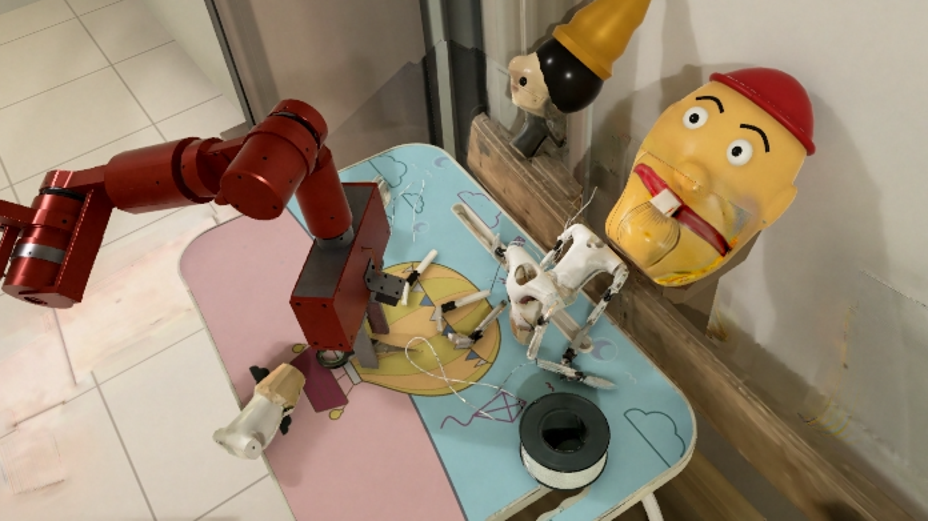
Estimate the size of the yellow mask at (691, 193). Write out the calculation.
True span ~ 24.9 cm
Opposite edges: (628, 257), (801, 84)
Apparent span = sqrt((801 - 628)**2 + (257 - 84)**2) = 245 px
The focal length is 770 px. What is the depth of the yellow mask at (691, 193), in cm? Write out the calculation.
Depth = focal length * true span / apparent span = 770 * 24.9 / 245 = 78.3 cm
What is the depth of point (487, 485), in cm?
75.3
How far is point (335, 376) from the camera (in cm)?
85.9
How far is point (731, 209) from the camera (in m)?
0.79
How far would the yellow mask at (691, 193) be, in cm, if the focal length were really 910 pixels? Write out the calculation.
Depth = focal length * true span / apparent span = 910 * 24.9 / 245 = 92.5 cm
